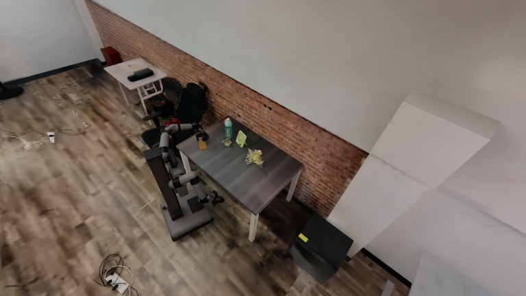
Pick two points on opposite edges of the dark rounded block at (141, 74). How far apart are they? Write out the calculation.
Real size ≈ 44.3 cm
Endpoints: (128, 80), (155, 69)
Size in pixels = √((155 − 128)² + (80 − 69)²) = 29 px
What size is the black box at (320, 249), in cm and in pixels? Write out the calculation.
Real size ≈ 57.4 cm
Endpoints: (305, 270), (336, 228)
Size in pixels = √((336 − 305)² + (270 − 228)²) = 52 px
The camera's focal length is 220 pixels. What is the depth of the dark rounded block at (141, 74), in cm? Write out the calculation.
Depth = focal length × real size ÷ size in pixels = 220 × 44.3 ÷ 29 = 336.1 cm
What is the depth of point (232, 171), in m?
2.304
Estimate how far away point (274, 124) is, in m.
2.453
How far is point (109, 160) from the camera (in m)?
3.189
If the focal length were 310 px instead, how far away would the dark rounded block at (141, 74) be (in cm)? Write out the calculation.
Depth = focal length × real size ÷ size in pixels = 310 × 44.3 ÷ 29 = 473.6 cm
